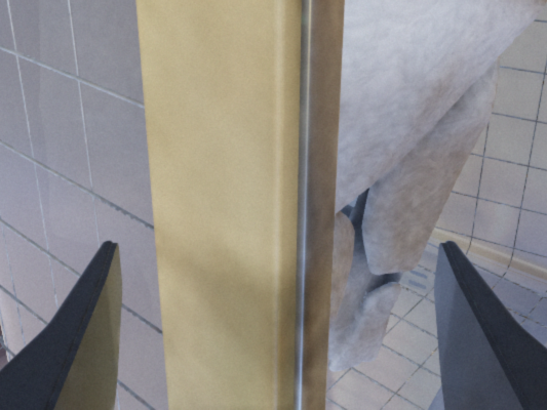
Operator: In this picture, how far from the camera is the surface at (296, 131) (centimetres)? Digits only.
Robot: 13.7
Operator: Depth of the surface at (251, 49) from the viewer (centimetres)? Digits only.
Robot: 12.9
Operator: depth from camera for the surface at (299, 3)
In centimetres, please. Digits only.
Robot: 12.6
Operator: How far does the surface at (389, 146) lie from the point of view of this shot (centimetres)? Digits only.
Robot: 30.4
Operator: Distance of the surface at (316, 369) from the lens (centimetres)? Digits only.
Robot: 16.6
